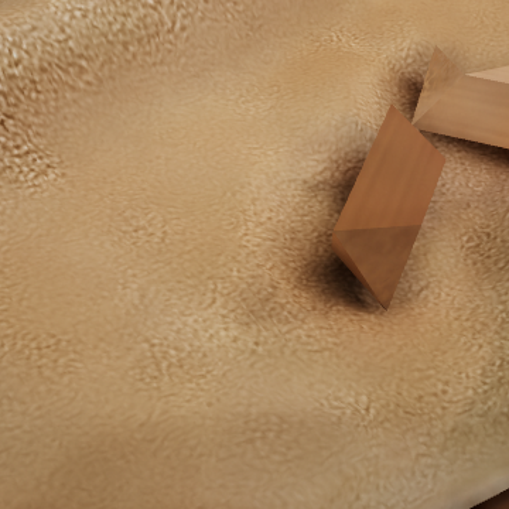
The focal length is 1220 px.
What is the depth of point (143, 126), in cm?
36.4
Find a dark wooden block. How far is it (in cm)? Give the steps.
Pixel: (396, 191)
Edges: (350, 192), (422, 221)
Size in pixels = sqrt((422 - 350)**2 + (221 - 192)**2) = 78 px
Physical size ~ 2.1 cm
Depth = focal length * physical size / size in pixels = 1220 * 2.1 / 78 = 32.8 cm
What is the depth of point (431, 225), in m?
0.36
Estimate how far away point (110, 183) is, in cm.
34.7
